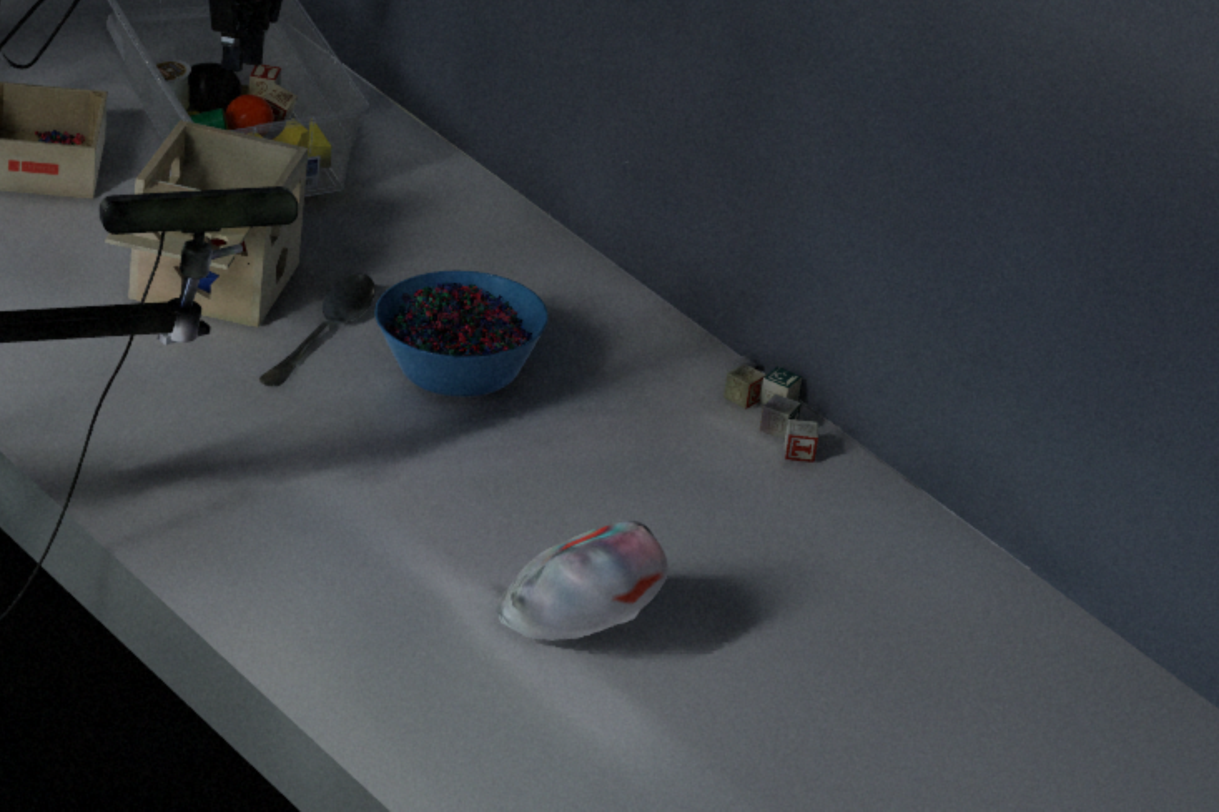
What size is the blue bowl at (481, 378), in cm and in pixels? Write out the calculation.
Actual size ≈ 16.8 cm
Endpoints: (382, 334), (541, 334)
Size in pixels = 541 − 382 = 159 px
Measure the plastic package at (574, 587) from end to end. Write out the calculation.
Actual size ≈ 17.0 cm
Endpoints: (497, 614), (664, 556)
Size in pixels = √((664 − 497)² + (614 − 556)²) = 177 px
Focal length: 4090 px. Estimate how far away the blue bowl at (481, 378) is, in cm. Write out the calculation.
Distance from the camera = focal length × actual size ÷ size in pixels = 4090 × 16.8 ÷ 159 = 432.2 cm
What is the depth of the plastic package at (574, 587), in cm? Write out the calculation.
Distance from the camera = focal length × actual size ÷ size in pixels = 4090 × 17.0 ÷ 177 = 392.8 cm
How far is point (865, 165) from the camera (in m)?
4.03
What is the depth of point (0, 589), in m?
5.57
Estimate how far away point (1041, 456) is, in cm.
393.3
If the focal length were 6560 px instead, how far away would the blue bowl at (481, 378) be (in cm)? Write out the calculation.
Distance from the camera = focal length × actual size ÷ size in pixels = 6560 × 16.8 ÷ 159 = 693.1 cm
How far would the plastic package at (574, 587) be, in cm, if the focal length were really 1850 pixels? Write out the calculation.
Distance from the camera = focal length × actual size ÷ size in pixels = 1850 × 17.0 ÷ 177 = 177.7 cm
